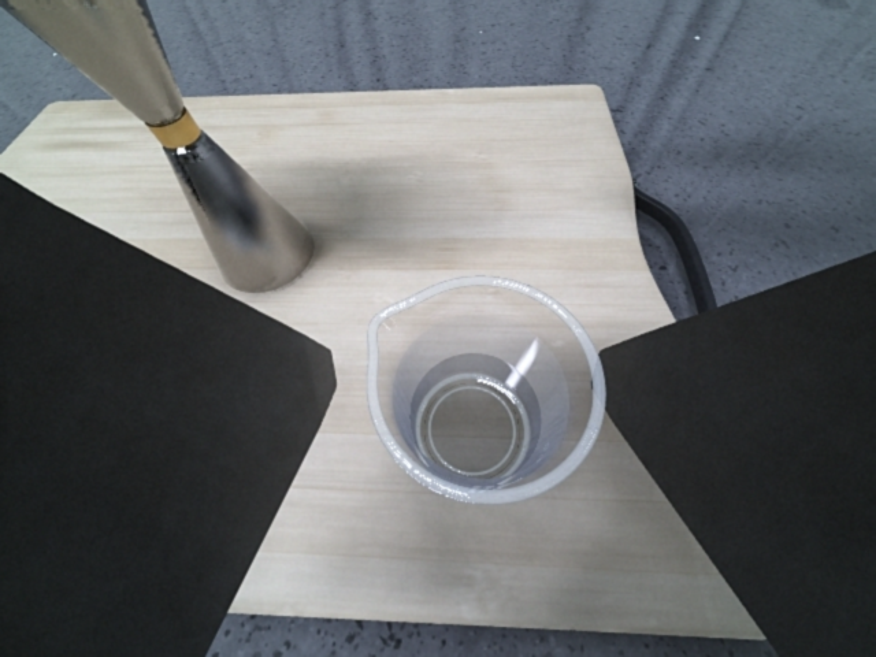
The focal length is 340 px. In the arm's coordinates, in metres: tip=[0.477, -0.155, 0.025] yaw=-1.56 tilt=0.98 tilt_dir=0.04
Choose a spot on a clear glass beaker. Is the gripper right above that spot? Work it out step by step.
Clear glass beaker: at (474, 381)
Going straight down, the gripper lands at: (463, 389)
Offset right in the picture ≈ 0.004 m
Offset up in the picture ≈ 0.003 m
Picture right, in the arm's axes = (cos(yaw), sin(yaw)) = (cos(-1.56), sin(-1.56)) = (0.011, -1.000)
Picture up, in the arm's axes = (-sin(yaw), cos(yaw)) = (1.000, 0.011)
Move = offset right × picture right + offset up × picture up = 0.004 × (0.011, -1.000) + 0.003 × (1.000, 0.011) = (0.003, -0.004) m
Target = tip + move = (0.477, -0.155) + (0.003, -0.004) = (0.480, -0.159) m
Length of the move = √(0.003² + (-0.004)²) = 0.005 m
Lined up (within 0.02 m)? 0.005 < 0.02, so yes
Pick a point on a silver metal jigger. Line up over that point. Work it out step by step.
Silver metal jigger: at (210, 179)
Going straight down, the gripper lands at: (463, 389)
Offset right in the picture ≈ -0.085 m
Offset up in the picture ≈ 0.069 m
Picture right, in the arm's axes = (cos(yaw), sin(yaw)) = (cos(-1.56), sin(-1.56)) = (0.011, -1.000)
Picture up, in the arm's axes = (-sin(yaw), cos(yaw)) = (1.000, 0.011)
Move = offset right × picture right + offset up × picture up = -0.085 × (0.011, -1.000) + 0.069 × (1.000, 0.011) = (0.068, 0.086) m
Target = tip + move = (0.477, -0.155) + (0.068, 0.086) = (0.545, -0.069) m
Length of the move = √(0.068² + 0.086²) = 0.110 m
Lined up already (within 0.02 m)? 0.110 ≥ 0.02, so no
